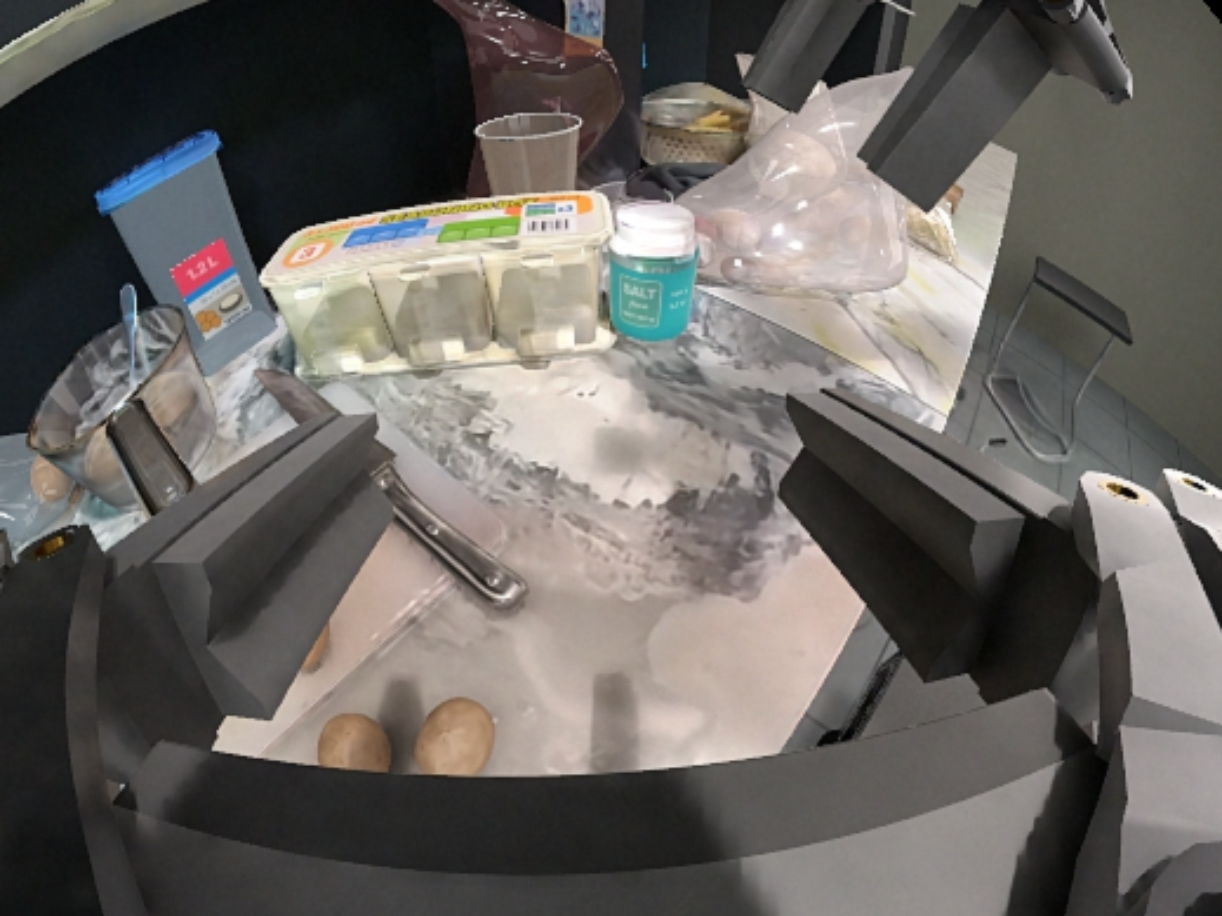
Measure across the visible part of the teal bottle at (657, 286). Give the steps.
True size ~ 5.9 cm
Edge pixels: (609, 282), (694, 289)
Size in pixels = sqrt((694 - 609)**2 + (289 - 282)**2) = 85 px
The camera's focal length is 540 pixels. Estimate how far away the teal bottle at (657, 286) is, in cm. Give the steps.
Distance = focal length * true size / size in pixels = 540 * 5.9 / 85 = 37.5 cm
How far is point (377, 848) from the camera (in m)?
0.02
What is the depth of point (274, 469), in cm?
6.6
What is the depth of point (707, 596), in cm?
26.5
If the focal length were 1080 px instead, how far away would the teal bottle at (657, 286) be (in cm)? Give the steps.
Distance = focal length * true size / size in pixels = 1080 * 5.9 / 85 = 75.0 cm
